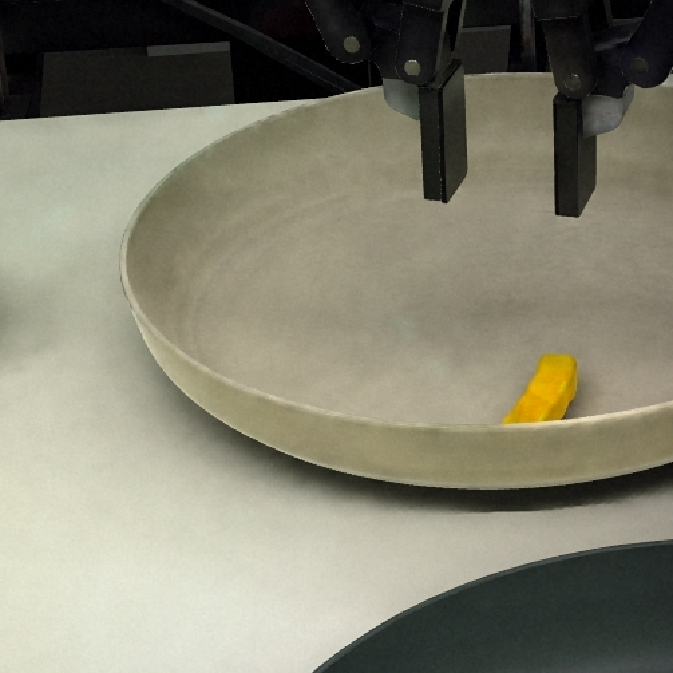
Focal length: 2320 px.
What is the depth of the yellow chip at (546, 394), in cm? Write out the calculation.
Actual size ≈ 1.4 cm
Edges: (528, 384), (567, 407)
Size in the image = √((567 − 528)² + (407 − 384)²) = 45 px
Distance from the camera = focal length × actual size ÷ size in the image = 2320 × 1.4 ÷ 45 = 72.2 cm
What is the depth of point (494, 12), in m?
0.979
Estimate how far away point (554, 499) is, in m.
0.693
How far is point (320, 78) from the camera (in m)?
0.971
